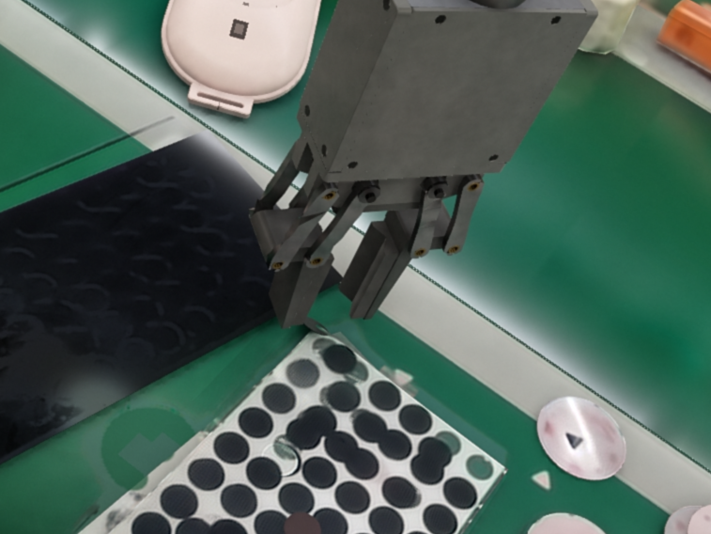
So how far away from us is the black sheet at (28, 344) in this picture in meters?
The range from the camera to the black sheet at (28, 344) is 0.544 metres.
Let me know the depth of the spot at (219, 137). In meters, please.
Relative to the camera, the spot at (219, 137) sits at a depth of 0.673 metres.
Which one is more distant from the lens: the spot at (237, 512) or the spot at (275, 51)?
Checking the spot at (237, 512) against the spot at (275, 51), the farther from the camera turns out to be the spot at (275, 51).
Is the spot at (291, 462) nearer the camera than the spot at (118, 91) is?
Yep
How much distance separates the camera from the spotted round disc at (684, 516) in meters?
Looking through the camera, the spotted round disc at (684, 516) is about 0.587 metres away.
